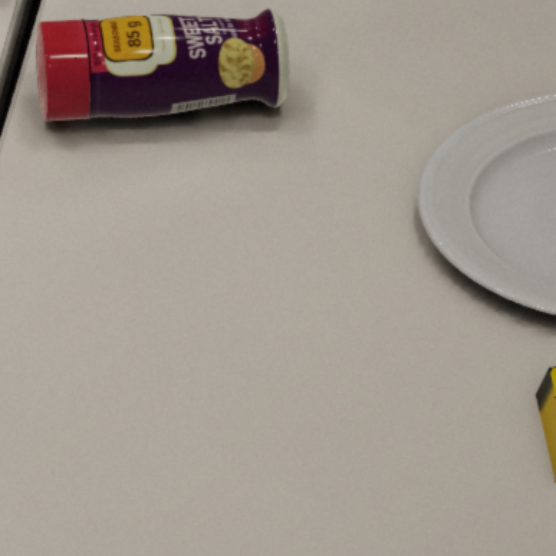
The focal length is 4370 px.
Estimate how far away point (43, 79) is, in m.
2.130
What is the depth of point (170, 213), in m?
2.092
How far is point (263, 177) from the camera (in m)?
2.116
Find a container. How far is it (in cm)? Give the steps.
Position in the image: (206, 49)
Opposite edges: (89, 68), (288, 57)
Apparent size = sqrt((288 - 89)**2 + (68 - 57)**2) = 199 px
True size ~ 9.8 cm
Distance from the camera = focal length * true size / apparent size = 4370 * 9.8 / 199 = 215.2 cm
